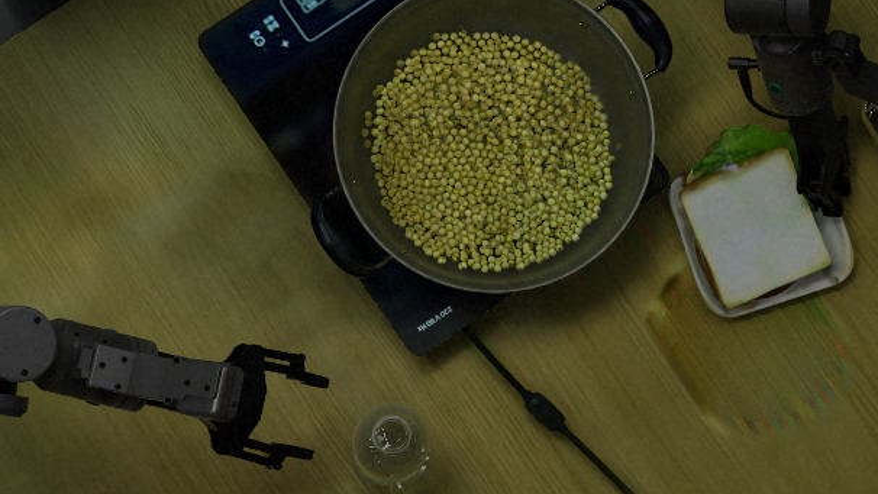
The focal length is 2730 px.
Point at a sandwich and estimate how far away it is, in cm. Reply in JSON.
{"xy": [728, 226], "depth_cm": 244.4}
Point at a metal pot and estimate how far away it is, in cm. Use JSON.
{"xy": [368, 65], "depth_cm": 237.5}
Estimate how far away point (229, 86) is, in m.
2.416
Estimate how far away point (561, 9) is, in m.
2.384
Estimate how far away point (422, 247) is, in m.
2.394
